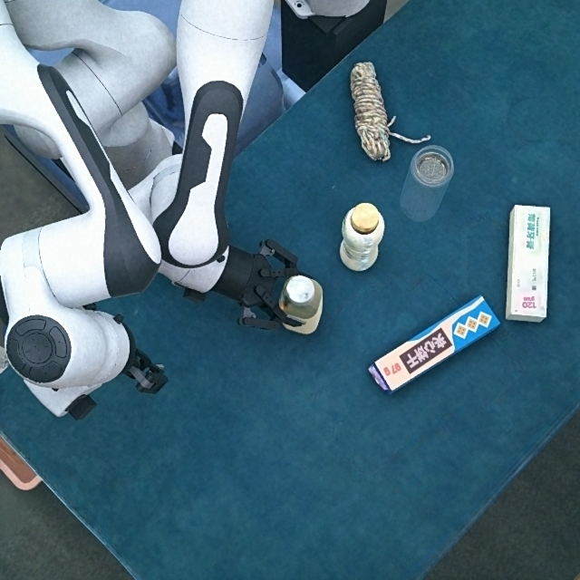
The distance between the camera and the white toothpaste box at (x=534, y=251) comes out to 5 feet.
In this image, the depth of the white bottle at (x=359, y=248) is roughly 5 feet.
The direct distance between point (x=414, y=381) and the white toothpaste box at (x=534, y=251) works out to 1 foot.
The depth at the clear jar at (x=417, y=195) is 5 feet.
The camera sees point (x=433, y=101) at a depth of 6 feet.
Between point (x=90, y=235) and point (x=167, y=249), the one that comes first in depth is point (x=90, y=235).
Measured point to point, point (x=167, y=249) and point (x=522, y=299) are 2 feet apart.
